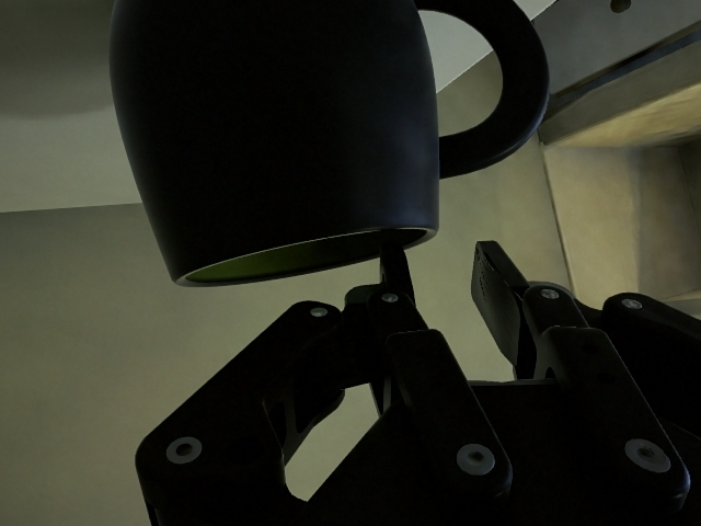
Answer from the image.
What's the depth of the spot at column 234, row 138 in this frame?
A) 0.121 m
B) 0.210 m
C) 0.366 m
A
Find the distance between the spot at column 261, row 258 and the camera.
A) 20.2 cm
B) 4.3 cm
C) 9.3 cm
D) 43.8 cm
A
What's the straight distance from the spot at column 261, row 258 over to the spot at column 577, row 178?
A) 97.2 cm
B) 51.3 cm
A
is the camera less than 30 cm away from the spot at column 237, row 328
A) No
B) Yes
A
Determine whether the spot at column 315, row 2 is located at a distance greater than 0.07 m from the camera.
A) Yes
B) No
A
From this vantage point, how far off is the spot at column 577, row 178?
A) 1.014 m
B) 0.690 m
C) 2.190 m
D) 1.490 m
A
